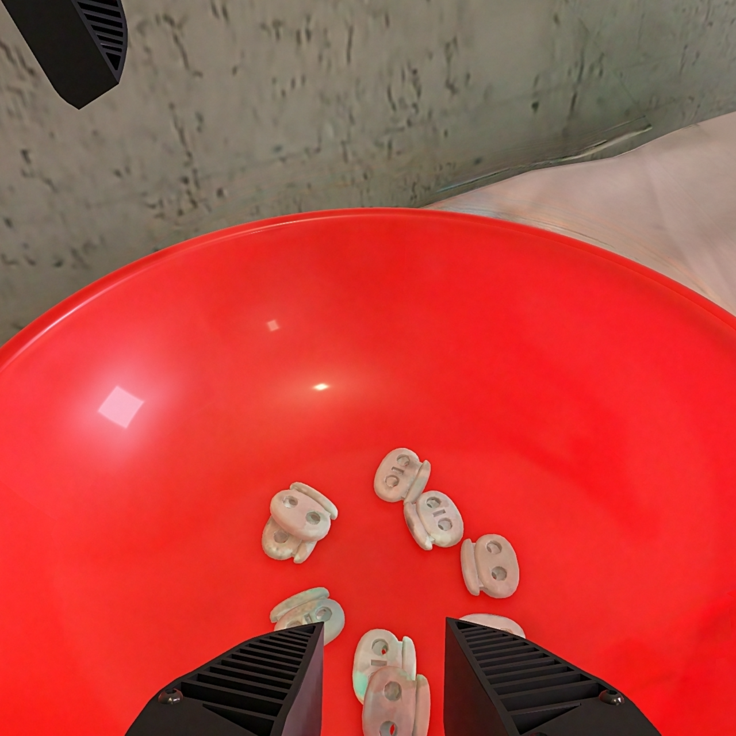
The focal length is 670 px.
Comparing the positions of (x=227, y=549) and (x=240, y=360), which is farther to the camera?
(x=240, y=360)

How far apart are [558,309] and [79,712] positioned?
8.18 inches

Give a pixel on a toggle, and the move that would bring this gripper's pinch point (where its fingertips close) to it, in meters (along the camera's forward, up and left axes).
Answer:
(375, 704), offset (0.042, -0.026, 0.001)

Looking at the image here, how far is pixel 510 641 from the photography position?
136mm

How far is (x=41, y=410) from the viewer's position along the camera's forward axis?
22.3cm

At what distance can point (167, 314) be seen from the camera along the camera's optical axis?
259 mm

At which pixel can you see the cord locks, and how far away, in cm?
(300,514), 23.7 cm

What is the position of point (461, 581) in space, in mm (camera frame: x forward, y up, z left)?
(232, -73, -32)

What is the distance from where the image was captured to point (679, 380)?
0.234 metres

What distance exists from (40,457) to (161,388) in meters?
0.052

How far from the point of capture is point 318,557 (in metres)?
0.239

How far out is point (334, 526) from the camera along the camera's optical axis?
9.79 inches

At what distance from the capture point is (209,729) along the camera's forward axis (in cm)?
10.0

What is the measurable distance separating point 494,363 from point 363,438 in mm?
62

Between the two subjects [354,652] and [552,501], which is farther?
[552,501]

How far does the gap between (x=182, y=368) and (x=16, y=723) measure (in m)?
0.133

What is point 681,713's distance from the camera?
0.182 meters

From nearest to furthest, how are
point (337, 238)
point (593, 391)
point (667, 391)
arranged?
point (667, 391)
point (593, 391)
point (337, 238)

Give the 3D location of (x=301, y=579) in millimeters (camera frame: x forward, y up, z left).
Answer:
(233, -73, 23)
